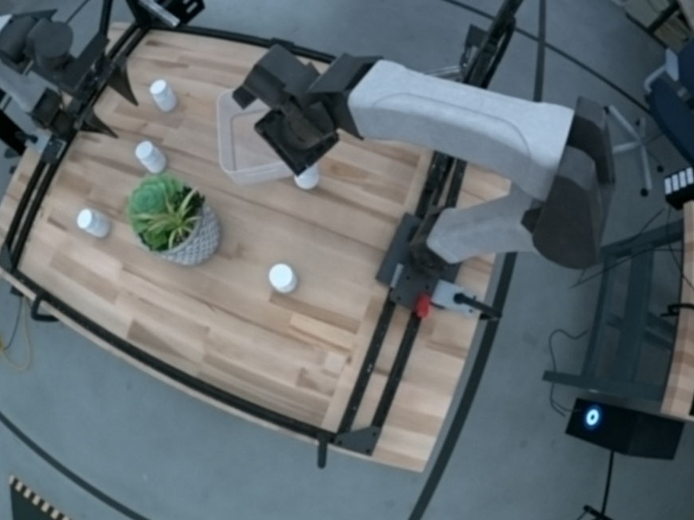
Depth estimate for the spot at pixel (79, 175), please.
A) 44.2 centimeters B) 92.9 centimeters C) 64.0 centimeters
C) 64.0 centimeters
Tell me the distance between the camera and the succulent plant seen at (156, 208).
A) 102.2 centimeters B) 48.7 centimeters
B) 48.7 centimeters
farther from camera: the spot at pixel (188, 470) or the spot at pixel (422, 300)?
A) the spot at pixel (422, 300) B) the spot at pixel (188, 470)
B) the spot at pixel (188, 470)
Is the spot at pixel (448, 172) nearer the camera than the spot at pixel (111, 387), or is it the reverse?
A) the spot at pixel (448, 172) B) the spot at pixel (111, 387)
A) the spot at pixel (448, 172)
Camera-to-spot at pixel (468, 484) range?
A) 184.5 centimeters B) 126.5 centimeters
B) 126.5 centimeters
